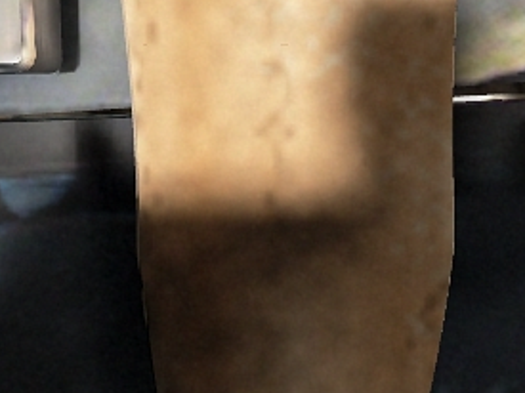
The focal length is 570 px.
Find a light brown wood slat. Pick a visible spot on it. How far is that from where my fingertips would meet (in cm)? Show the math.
Where the fingertips would meet: at (257, 209), depth ≈ 7.1 cm
Light brown wood slat: at (291, 231), depth ≈ 10.8 cm
Ahead = object depth - fingertip depth = 10.8 - 7.1 = 3.7 cm
Right of the fingertips ≈ 0.7 cm
Down from the fingertips ≈ 0.9 cm
Distance = sqrt(ahead^2 + right^2 + down^2) = sqrt(3.7^2 + 0.7^2 + 0.9^2) = 3.9 cm
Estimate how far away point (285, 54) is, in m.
0.105
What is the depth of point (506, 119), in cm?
13.0
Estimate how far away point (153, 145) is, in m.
0.105
